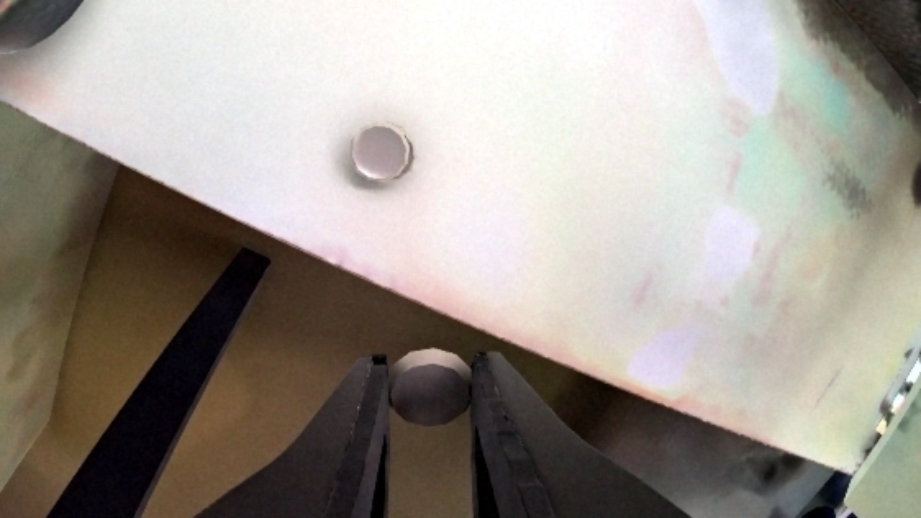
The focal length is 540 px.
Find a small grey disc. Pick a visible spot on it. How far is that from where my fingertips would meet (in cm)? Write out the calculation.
Where the fingertips would meet: pixel (429, 381), depth ≈ 9.7 cm
Small grey disc: pixel (418, 376), depth ≈ 9.4 cm
Ahead = object depth - fingertip depth = 9.4 - 9.7 = -0.3 cm
Right of the fingertips ≈ -0.2 cm
Down from the fingertips ≈ -0.2 cm
Straight-line distance = sqrt(ahead^2 + right^2 + down^2) = sqrt((-0.3)^2 + (-0.2)^2 + (-0.2)^2) = 0.4 cm
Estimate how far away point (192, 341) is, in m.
0.590
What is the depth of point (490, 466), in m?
0.067
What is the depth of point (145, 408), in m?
0.448
